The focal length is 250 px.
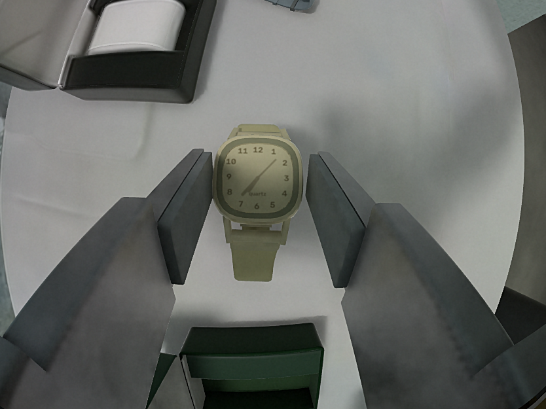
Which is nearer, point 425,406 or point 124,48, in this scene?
point 425,406

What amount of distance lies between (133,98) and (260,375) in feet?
0.742

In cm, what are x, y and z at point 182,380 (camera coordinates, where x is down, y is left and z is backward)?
(13.3, 6.5, -14.7)

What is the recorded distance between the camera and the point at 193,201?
0.063 meters

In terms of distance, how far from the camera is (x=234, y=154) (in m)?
0.092

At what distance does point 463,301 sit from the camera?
23 millimetres

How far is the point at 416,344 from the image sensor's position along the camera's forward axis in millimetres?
26

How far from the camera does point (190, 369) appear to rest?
0.150 meters

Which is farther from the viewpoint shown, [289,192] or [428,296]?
[289,192]

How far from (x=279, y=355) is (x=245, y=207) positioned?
0.123 meters

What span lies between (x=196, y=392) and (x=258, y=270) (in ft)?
0.477

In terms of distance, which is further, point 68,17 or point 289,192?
point 68,17

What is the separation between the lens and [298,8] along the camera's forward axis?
0.526ft

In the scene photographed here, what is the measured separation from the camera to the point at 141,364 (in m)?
0.033

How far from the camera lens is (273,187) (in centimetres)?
9.1

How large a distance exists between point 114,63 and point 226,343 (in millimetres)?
214

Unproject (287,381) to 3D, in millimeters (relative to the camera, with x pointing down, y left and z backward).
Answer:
(161, -16, -189)
